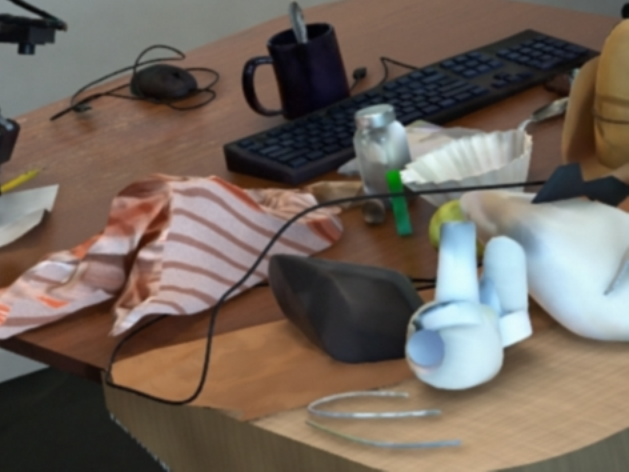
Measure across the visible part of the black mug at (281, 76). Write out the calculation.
Real span ≈ 12.0 cm
Endpoints: (242, 87), (342, 60)
Apparent span = √((342 - 242)² + (87 - 60)²) = 104 px
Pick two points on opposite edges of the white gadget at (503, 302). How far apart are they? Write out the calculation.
Real span ≈ 10.2 cm
Endpoints: (498, 236), (507, 345)
Apparent span = √((507 - 498)² + (345 - 236)²) = 109 px
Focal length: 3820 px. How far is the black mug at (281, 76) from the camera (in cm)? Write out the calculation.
Distance from the camera = focal length × real span / apparent span = 3820 × 12.0 / 104 = 440.8 cm
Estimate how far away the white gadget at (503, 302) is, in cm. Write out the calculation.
Distance from the camera = focal length × real span / apparent span = 3820 × 10.2 / 109 = 357.5 cm
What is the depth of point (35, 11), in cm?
441.7
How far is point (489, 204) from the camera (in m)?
3.671
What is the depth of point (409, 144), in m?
4.223
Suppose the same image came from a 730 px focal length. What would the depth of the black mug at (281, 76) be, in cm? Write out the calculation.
Distance from the camera = focal length × real span / apparent span = 730 × 12.0 / 104 = 84.2 cm
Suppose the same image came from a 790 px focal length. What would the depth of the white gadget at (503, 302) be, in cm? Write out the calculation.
Distance from the camera = focal length × real span / apparent span = 790 × 10.2 / 109 = 73.9 cm
